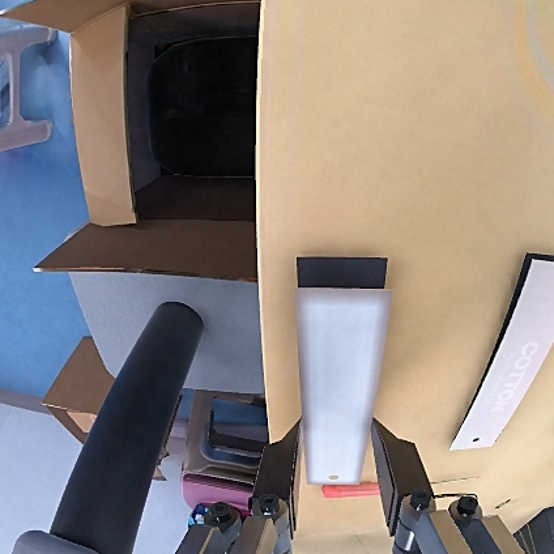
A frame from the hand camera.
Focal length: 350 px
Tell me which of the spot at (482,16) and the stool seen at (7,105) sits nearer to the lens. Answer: The spot at (482,16)
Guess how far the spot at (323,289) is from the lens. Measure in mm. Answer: 102 millimetres
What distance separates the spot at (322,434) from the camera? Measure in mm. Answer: 139 millimetres
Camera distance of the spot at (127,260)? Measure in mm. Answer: 444 millimetres
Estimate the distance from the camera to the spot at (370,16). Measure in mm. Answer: 79 millimetres
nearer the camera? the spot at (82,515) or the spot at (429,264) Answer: The spot at (429,264)
